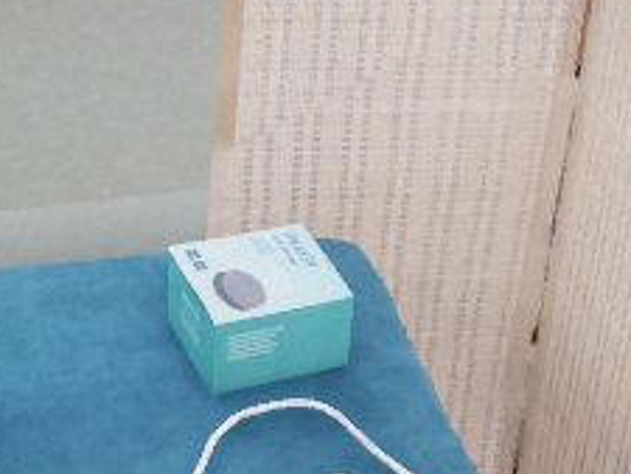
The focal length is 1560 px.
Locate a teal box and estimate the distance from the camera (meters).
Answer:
[295,329], 1.741 meters

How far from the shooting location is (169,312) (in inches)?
73.07

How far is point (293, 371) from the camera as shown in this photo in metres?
1.773

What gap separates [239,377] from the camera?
1.746 m

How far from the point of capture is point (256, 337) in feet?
5.662

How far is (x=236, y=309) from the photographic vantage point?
171.8 cm

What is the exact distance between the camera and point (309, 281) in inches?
69.68

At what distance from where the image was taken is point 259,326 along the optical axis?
171.9 cm

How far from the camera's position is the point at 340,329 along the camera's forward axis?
1.767m
